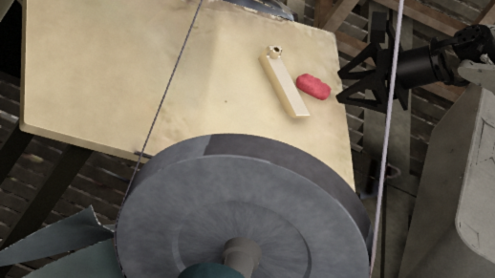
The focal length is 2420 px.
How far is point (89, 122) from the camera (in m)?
3.31
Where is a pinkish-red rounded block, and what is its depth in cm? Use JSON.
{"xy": [308, 86], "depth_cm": 358.9}
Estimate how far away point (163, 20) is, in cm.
354.6
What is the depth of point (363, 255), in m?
3.03
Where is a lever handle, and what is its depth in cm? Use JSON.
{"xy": [285, 93], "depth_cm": 354.3}
